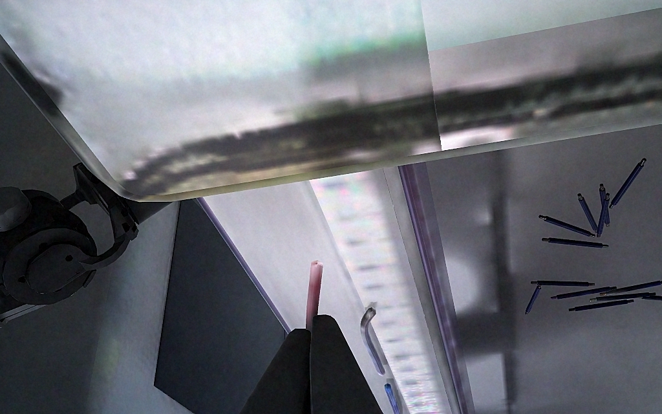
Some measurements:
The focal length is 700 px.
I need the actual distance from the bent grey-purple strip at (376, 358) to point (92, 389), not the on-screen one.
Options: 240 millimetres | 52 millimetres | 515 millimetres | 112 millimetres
515 millimetres
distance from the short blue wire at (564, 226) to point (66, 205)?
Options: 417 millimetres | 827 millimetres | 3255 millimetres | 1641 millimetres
417 millimetres
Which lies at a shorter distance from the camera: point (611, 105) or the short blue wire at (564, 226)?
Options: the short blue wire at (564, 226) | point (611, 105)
point (611, 105)
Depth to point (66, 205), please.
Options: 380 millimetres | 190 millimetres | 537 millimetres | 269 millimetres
537 millimetres
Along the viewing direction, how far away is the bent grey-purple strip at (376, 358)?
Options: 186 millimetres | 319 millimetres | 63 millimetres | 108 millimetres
186 millimetres
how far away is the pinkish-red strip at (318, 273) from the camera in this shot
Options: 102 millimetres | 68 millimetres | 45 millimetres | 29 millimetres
102 millimetres
